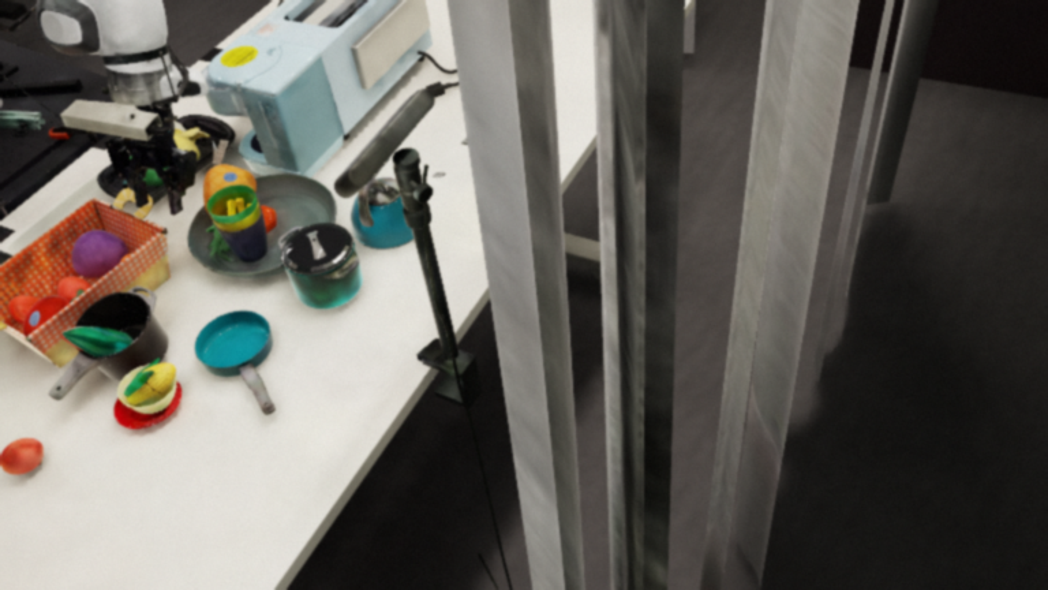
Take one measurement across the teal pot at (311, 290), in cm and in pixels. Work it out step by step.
Physical size ≈ 10.6 cm
Edges: (295, 290), (361, 269)
Size in pixels = sqrt((361 - 295)^2 + (290 - 269)^2) = 69 px
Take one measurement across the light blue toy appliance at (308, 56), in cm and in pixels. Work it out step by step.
Physical size ≈ 24.2 cm
Edges: (267, 16), (366, 112)
Size in pixels = sqrt((366 - 267)^2 + (112 - 16)^2) = 138 px
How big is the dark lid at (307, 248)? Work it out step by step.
Physical size ≈ 11.1 cm
Edges: (281, 248), (351, 248)
Size in pixels = 351 - 281 = 70 px
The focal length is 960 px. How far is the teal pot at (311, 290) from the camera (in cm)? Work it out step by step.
Distance = focal length * physical size / size in pixels = 960 * 10.6 / 69 = 147.5 cm
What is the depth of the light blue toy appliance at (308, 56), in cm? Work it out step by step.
Distance = focal length * physical size / size in pixels = 960 * 24.2 / 138 = 168.3 cm
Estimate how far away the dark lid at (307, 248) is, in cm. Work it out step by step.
Distance = focal length * physical size / size in pixels = 960 * 11.1 / 70 = 152.2 cm
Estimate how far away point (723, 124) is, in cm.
296.2
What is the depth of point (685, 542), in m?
1.994
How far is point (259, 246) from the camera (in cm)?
155.2
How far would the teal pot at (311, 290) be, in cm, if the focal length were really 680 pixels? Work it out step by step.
Distance = focal length * physical size / size in pixels = 680 * 10.6 / 69 = 104.5 cm
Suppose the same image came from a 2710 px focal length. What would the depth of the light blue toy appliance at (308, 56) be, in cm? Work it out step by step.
Distance = focal length * physical size / size in pixels = 2710 * 24.2 / 138 = 475.2 cm
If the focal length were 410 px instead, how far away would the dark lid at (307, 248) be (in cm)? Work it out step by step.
Distance = focal length * physical size / size in pixels = 410 * 11.1 / 70 = 65.0 cm
